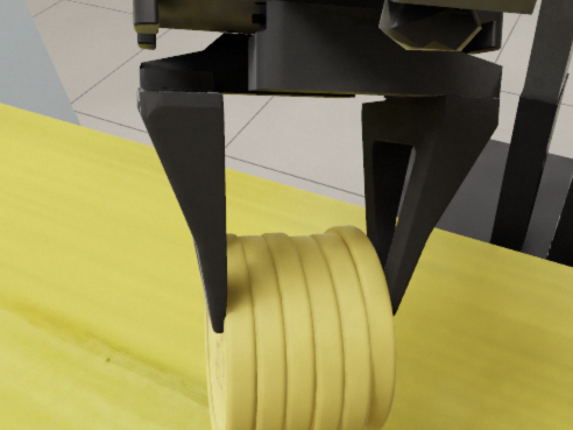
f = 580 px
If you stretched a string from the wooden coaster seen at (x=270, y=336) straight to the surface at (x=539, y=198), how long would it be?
Best guess: 40.6 inches.
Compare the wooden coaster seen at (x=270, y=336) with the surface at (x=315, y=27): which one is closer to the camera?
The surface at (x=315, y=27) is in front.
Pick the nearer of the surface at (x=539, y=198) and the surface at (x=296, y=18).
The surface at (x=296, y=18) is closer to the camera.
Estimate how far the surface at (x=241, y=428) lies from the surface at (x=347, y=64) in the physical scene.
4.5 inches
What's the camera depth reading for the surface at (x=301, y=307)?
7.2 inches, roughly.
